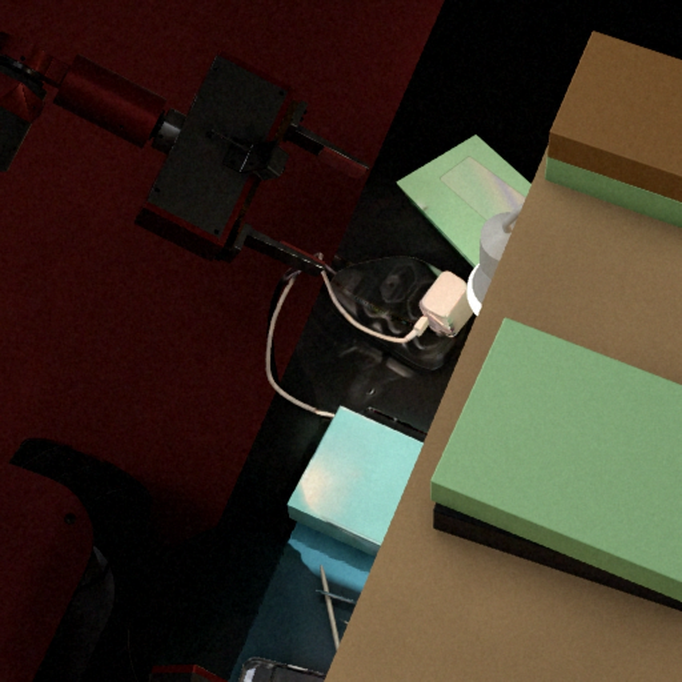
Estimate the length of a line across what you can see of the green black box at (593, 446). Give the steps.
Real span ~ 10.5 cm
Edge pixels: (552, 548), (627, 364)
Span in the image = sqrt((627 - 552)**2 + (548 - 364)**2) = 199 px
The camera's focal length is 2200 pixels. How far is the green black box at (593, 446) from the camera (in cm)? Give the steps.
Depth = focal length * real span / span in the image = 2200 * 10.5 / 199 = 116.1 cm
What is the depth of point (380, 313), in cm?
189.3
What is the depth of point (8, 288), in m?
2.789
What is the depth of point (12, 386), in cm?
273.3
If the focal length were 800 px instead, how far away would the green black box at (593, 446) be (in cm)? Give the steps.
Depth = focal length * real span / span in the image = 800 * 10.5 / 199 = 42.2 cm
